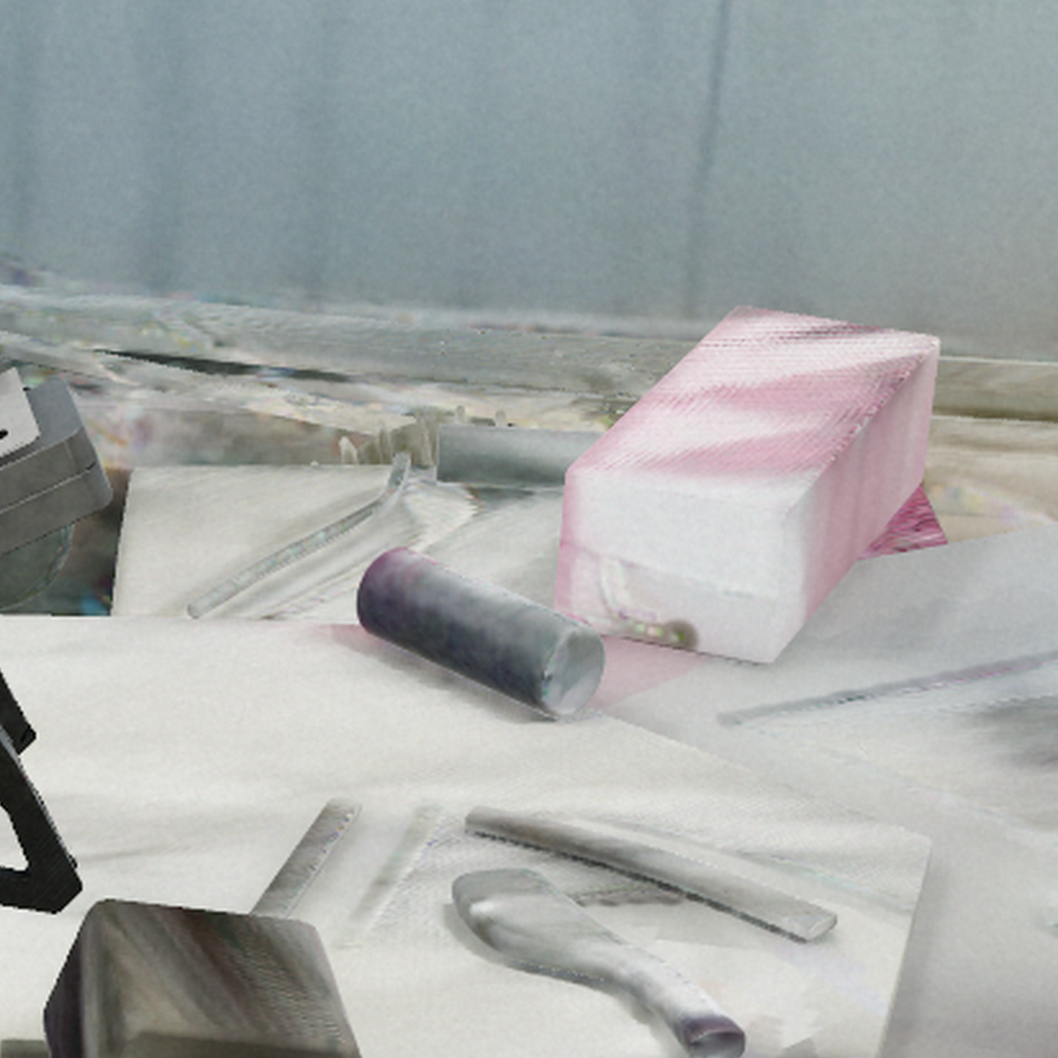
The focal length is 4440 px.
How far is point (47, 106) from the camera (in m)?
2.685
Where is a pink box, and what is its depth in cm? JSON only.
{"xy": [756, 442], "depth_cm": 162.7}
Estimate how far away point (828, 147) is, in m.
2.665
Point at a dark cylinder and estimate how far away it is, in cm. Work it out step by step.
Location: (476, 625)
Edges: (362, 577), (600, 685)
Size in the image = √((600 - 362)² + (685 - 577)²) = 261 px
True size ≈ 9.6 cm
Depth = focal length × true size / size in the image = 4440 × 9.6 / 261 = 163.3 cm
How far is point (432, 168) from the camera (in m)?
2.687
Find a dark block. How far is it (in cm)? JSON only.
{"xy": [152, 1043], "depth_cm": 120.5}
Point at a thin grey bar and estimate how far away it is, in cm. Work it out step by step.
Location: (717, 884)
Edges: (472, 808), (834, 926)
Size in the image = √((834 - 472)² + (926 - 808)²) = 381 px
True size ≈ 12.8 cm
Depth = focal length × true size / size in the image = 4440 × 12.8 / 381 = 149.2 cm
